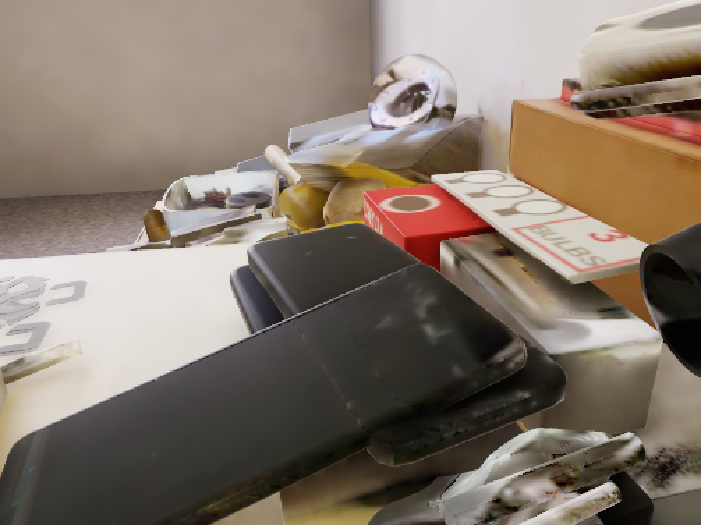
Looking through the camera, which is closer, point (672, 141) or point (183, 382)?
point (183, 382)

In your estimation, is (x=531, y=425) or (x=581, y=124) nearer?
(x=531, y=425)

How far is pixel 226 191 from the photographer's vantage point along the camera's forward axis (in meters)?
0.907

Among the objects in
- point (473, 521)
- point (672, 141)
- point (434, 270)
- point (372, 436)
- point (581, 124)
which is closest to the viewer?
point (473, 521)

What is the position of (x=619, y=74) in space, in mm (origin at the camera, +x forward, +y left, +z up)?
(66, -33, 23)

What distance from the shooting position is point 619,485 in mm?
154

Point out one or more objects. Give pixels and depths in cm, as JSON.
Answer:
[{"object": "lamp housing", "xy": [393, 121], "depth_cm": 102.2}, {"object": "black slab", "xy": [155, 449], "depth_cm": 19.0}]

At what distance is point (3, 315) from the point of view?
31.8 centimetres

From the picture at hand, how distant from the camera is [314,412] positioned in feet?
0.586

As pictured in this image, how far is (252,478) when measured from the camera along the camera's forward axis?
0.547ft

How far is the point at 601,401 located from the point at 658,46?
17.1cm

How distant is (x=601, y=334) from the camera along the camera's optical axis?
0.657 feet

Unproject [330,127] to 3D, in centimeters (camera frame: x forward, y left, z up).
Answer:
(115.7, 3.8, 27.9)

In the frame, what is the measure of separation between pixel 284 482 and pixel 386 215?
0.179 m

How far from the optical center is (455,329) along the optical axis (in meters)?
0.188

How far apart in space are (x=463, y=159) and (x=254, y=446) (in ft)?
2.921

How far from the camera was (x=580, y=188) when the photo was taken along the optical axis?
1.030 ft

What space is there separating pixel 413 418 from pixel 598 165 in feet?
0.644
